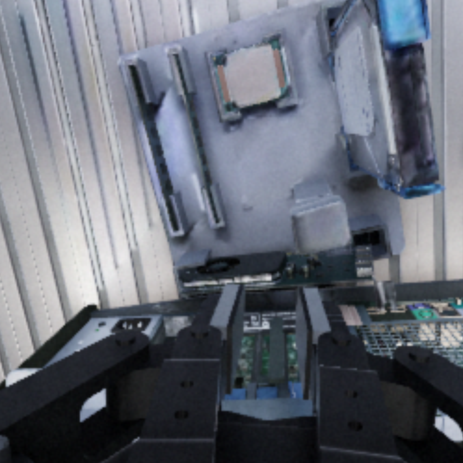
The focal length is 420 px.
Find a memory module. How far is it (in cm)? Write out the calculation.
Pixel: (207, 188)
Opposite edges: (177, 57), (217, 221)
Apparent size = √((217 - 177)² + (221 - 57)²) = 169 px
Physical size ≈ 13.4 cm
Depth = focal length × physical size / apparent size = 420 × 13.4 / 169 = 33.3 cm
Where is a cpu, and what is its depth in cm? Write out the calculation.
Pixel: (263, 75)
Opposite edges: (219, 83), (284, 67)
Apparent size = √((284 - 219)² + (83 - 67)²) = 67 px
Physical size ≈ 5.3 cm
Depth = focal length × physical size / apparent size = 420 × 5.3 / 67 = 33.2 cm
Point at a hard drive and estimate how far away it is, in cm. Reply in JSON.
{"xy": [396, 69], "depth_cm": 19.5}
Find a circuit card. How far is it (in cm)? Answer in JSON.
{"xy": [259, 272], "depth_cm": 30.9}
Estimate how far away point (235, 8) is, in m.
0.34
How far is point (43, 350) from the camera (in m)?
0.32
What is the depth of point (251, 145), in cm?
36.0
